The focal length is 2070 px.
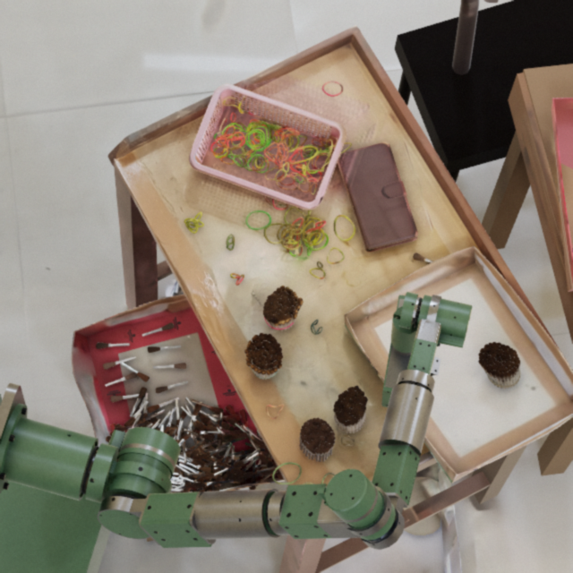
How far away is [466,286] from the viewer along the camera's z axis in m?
3.380

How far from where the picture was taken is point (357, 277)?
11.109ft

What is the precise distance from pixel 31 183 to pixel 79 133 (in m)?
0.146

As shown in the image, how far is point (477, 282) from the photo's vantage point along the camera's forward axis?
11.102 ft

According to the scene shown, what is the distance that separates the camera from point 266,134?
11.327 feet

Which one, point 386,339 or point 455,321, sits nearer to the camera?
point 455,321

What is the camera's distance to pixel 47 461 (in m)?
2.935

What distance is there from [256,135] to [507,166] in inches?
24.18

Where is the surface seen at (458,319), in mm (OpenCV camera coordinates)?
(241, 46, 2897)

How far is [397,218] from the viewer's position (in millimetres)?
3401

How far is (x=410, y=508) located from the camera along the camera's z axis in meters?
3.862

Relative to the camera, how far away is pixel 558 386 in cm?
329.5

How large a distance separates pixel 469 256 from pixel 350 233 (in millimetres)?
200

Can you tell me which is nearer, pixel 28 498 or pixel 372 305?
pixel 372 305

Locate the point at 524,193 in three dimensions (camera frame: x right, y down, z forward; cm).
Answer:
(45.2, -17.6, 393.1)

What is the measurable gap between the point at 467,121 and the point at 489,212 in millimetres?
295

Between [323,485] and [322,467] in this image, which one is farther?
[322,467]
